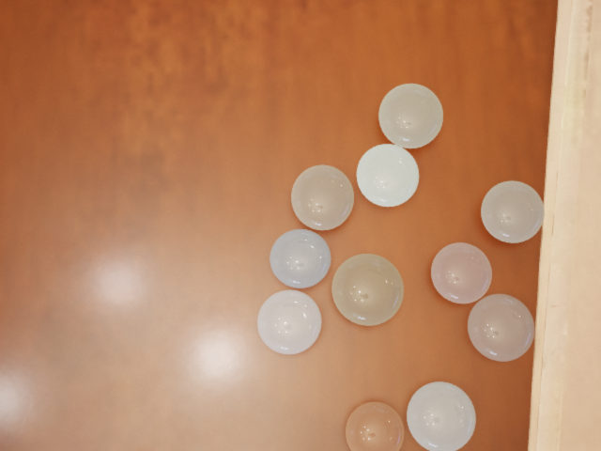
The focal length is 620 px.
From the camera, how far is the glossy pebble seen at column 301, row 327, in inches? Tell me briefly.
7.0 inches or so.
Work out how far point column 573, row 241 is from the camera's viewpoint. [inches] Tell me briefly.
Maybe 7.4 inches.
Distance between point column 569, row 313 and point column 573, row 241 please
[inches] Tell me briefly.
The distance is about 0.9 inches.
